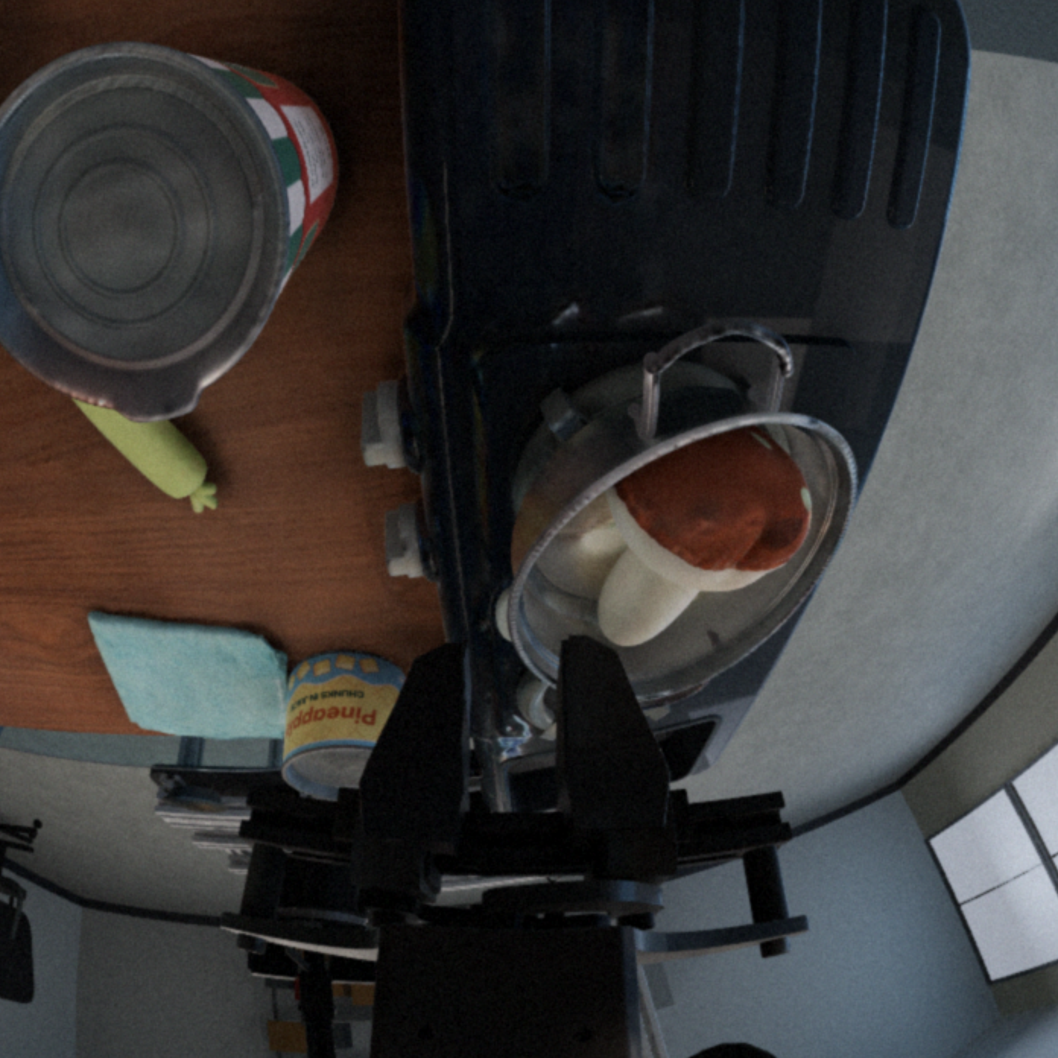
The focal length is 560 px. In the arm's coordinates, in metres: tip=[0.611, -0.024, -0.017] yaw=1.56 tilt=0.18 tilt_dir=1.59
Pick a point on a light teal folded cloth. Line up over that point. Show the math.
Light teal folded cloth: pixel (236, 669)
Going straight down, the gripper lands at: (479, 498)
Gap right in the image ≈ -0.128 m
Gap up in the image ≈ -0.124 m
Image right, in the arm's axes = (cos(yaw), sin(yaw)) = (cos(1.56), sin(1.56)) = (0.011, 1.000)
Image up, in the arm's axes = (-sin(yaw), cos(yaw)) = (-1.000, 0.011)
Move = gap right * image right + gap up * image up = -0.128 * (0.011, 1.000) + (-0.124) * (-1.000, 0.011) = (0.123, -0.129) m
New position = tip + move = (0.611, -0.024) + (0.123, -0.129) = (0.734, -0.153) m
Distance to move = sqrt(0.123^2 + (-0.129)^2) = 0.178 m
Already lined up (within 0.02 m)? 0.178 >= 0.02, so no
